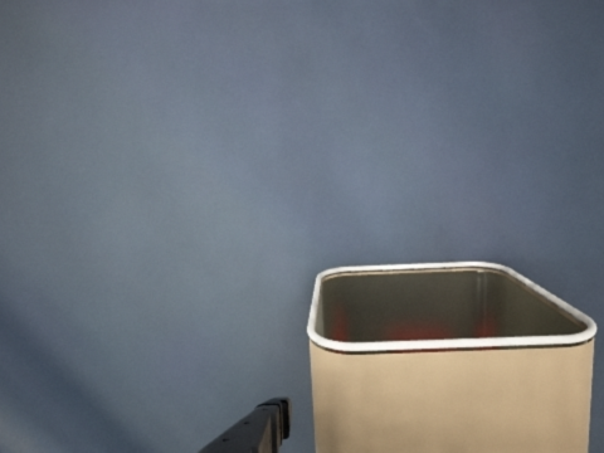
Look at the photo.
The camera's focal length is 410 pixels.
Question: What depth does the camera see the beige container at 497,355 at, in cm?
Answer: Around 9.4 centimeters.

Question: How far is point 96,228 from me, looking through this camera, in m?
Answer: Around 0.175 meters.

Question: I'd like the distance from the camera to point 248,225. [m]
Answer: Around 0.170 meters.

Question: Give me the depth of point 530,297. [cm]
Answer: Around 13.2 centimeters.

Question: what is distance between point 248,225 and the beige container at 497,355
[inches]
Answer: Around 4.2 inches.

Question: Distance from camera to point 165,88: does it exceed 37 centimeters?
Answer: No.

